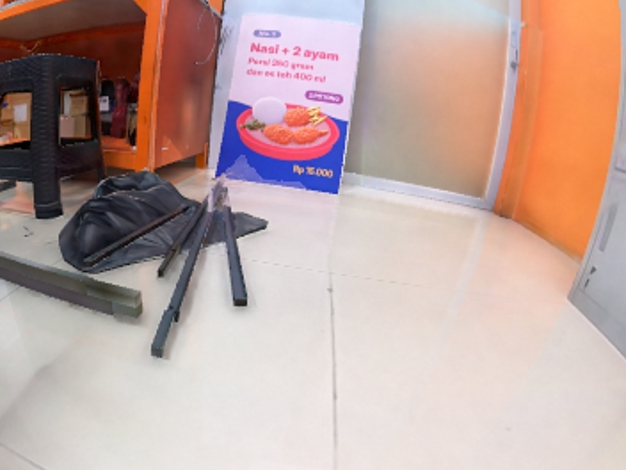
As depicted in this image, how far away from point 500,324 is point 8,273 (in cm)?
103.9

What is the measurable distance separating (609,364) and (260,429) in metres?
0.781

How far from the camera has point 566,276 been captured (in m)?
1.032

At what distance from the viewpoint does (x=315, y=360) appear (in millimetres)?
481

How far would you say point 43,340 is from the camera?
0.366 metres

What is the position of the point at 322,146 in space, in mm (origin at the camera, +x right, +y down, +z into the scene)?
(52, -421, 1575)

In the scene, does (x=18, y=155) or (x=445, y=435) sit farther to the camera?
(x=18, y=155)

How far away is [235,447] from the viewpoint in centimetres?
31.1

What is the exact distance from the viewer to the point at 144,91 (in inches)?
38.57

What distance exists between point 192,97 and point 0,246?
1.083 meters

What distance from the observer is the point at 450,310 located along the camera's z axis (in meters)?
0.689

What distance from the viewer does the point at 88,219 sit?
2.123ft

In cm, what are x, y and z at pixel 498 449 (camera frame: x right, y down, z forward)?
(26.1, 28.1, 34.1)

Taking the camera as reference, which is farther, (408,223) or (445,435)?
(408,223)

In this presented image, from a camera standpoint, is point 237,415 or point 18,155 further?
point 18,155

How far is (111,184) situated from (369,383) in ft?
2.946

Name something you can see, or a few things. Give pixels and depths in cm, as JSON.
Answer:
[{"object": "food banner", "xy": [292, 93], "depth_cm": 154.4}, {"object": "black plastic bag", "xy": [130, 207], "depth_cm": 80.1}, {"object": "black metal bar", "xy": [240, 287], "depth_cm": 60.6}, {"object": "black plastic stool", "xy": [45, 161], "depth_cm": 72.9}]

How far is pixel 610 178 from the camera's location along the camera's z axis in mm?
693
